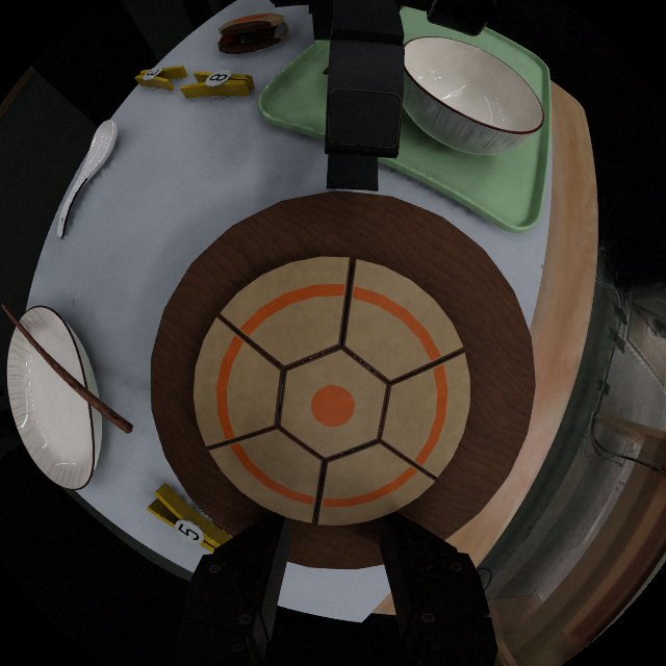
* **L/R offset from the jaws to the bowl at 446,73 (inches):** 3.9 to the right
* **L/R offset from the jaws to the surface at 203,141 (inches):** 4.5 to the left
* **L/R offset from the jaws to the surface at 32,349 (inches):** 12.8 to the left
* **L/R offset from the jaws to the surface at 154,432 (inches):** 5.7 to the left
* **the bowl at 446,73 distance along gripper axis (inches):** 1.2
